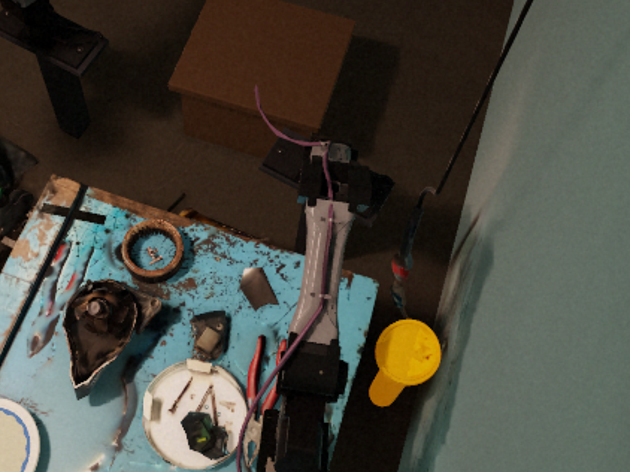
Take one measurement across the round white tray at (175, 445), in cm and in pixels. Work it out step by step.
True size ≈ 16.4 cm
Edge pixels: (176, 467), (207, 363)
Size in pixels = sqrt((207 - 176)^2 + (467 - 363)^2) = 109 px
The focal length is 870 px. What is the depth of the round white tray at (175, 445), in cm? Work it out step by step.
Depth = focal length * true size / size in pixels = 870 * 16.4 / 109 = 130.9 cm
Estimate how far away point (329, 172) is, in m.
1.164
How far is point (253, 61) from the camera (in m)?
1.838
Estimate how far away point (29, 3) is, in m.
1.564
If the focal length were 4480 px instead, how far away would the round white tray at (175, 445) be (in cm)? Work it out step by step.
Depth = focal length * true size / size in pixels = 4480 * 16.4 / 109 = 674.1 cm
